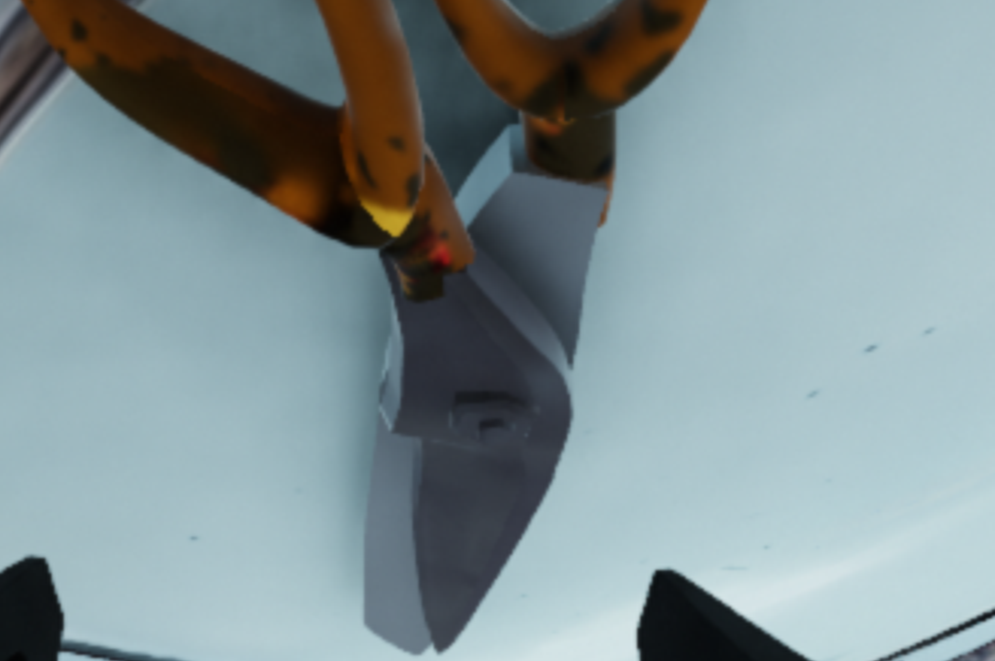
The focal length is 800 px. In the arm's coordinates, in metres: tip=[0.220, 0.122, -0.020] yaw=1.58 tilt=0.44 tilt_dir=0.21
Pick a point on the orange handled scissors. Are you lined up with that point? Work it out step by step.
Orange handled scissors: pixel (502, 262)
Spot straight below the gripper: (329, 340)
Error right in the picture ≈ 0.023 m
Error up in the picture ≈ 0.034 m
Picture right, in the arm's axes = (cos(yaw), sin(yaw)) = (cos(1.58), sin(1.58)) = (-0.009, 1.000)
Picture up, in the arm's axes = (-sin(yaw), cos(yaw)) = (-1.000, -0.009)
Move = error right × picture right + error up × picture up = 0.023 × (-0.009, 1.000) + 0.034 × (-1.000, -0.009) = (-0.034, 0.023) m
Target = tip + move = (0.220, 0.122) + (-0.034, 0.023) = (0.186, 0.145) m
Distance to move = √((-0.034)² + 0.023²) = 0.041 m
Lined up (within 0.02 m)? 0.041 ≥ 0.02, so no
